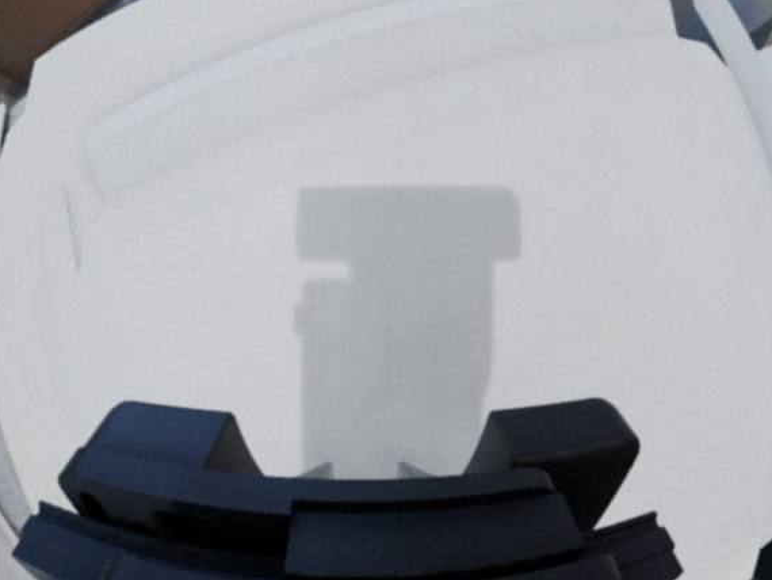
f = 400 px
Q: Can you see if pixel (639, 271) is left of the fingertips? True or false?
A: false
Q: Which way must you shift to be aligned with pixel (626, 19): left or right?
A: right
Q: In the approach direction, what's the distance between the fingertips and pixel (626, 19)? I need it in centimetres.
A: 10
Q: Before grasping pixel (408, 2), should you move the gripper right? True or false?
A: true
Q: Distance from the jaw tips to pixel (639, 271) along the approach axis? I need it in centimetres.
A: 5
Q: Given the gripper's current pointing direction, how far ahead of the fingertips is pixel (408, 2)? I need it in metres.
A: 0.09
